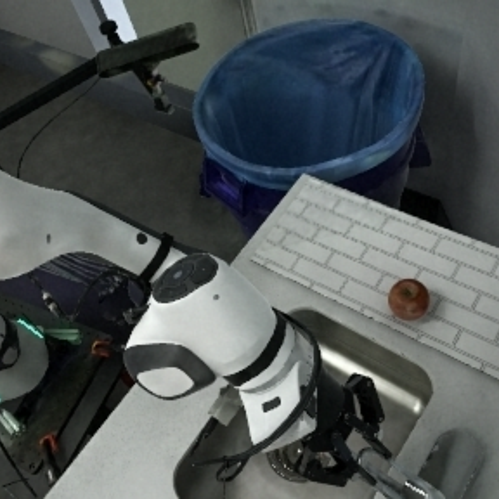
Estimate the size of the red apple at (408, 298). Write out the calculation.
Real span: about 6.5 cm
Edges: (408, 279), (408, 320)
Span in pixels = 320 - 279 = 41 px
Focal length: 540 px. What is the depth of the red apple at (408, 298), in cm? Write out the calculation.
Depth = focal length * real span / span in pixels = 540 * 6.5 / 41 = 85.6 cm
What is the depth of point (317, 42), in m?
1.48
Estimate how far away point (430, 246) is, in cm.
94.9
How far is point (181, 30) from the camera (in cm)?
86.2
